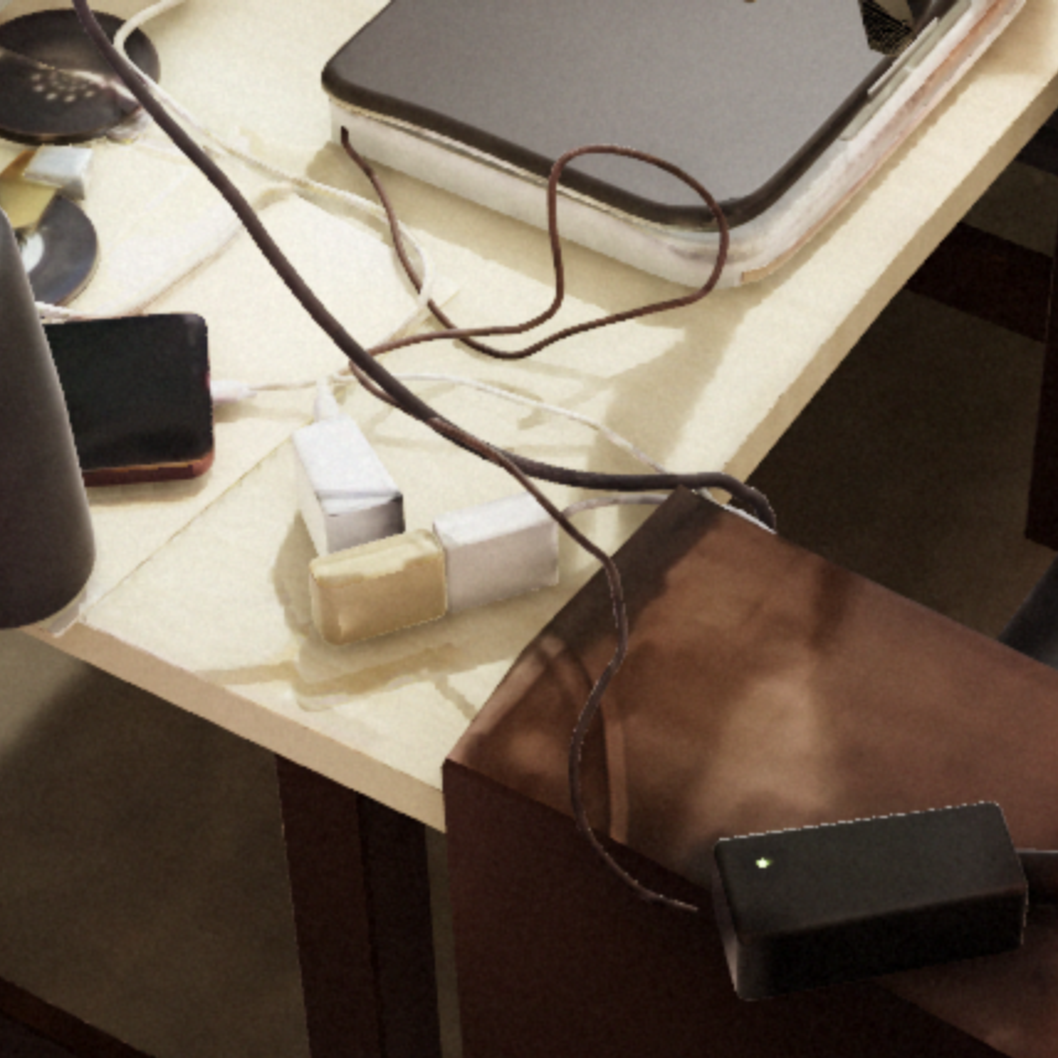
Input: Length of the small adapter at (369, 596) (longest side), in meters?
Output: 0.09 m
Input: Estimate how far from the lens the thin dark brown cable at (723, 236) is. Measure in meters.
Output: 1.39 m
Input: What's the spatial distance between the thin dark brown cable at (723, 236) and the white charger block at (334, 463), in meters?
Output: 0.18 m
